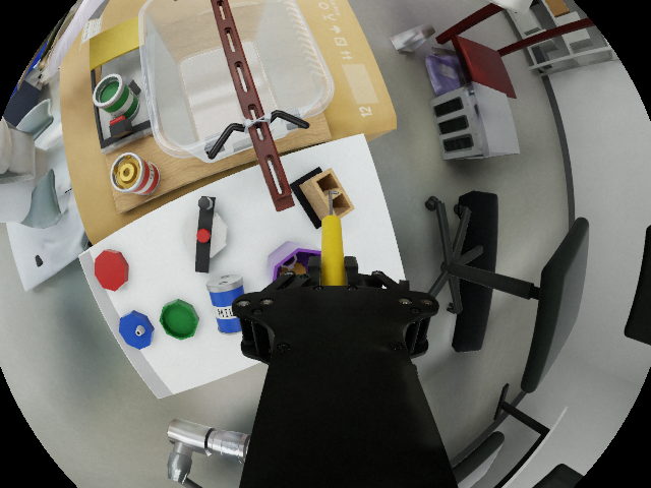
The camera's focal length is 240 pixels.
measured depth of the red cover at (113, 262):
25.4 cm
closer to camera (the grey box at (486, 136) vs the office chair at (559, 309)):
the office chair
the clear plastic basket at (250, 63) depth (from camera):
31.3 cm
